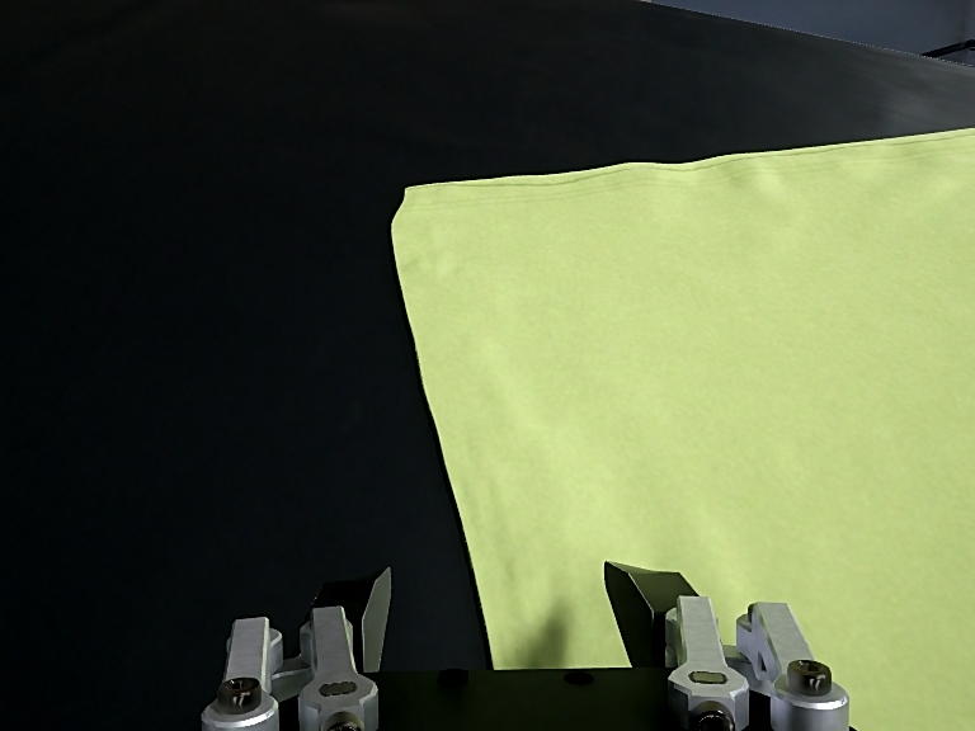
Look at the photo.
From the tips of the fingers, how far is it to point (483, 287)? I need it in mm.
144
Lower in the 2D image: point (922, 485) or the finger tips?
the finger tips
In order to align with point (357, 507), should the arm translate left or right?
left
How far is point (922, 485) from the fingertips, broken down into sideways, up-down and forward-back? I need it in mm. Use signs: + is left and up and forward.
(-140, 15, 42)
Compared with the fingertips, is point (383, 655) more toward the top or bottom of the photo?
bottom
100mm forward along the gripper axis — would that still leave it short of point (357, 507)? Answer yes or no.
no
